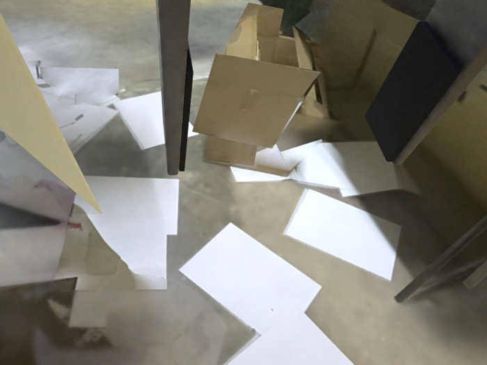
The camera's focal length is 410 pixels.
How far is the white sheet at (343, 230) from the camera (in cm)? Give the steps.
Real size ≈ 35.1 cm
Edge pixels: (297, 210), (396, 253)
Apparent size = √((396 - 297)² + (253 - 210)²) = 108 px
Depth = focal length × real size / apparent size = 410 × 35.1 / 108 = 133.2 cm
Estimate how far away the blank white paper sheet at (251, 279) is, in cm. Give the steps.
Real size ≈ 32.6 cm
Edge pixels: (206, 244), (291, 310)
Apparent size = √((291 - 206)² + (310 - 244)²) = 108 px
Depth = focal length × real size / apparent size = 410 × 32.6 / 108 = 123.8 cm
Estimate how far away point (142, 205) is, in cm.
141.1
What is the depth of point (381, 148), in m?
0.181
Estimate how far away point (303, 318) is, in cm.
116.5
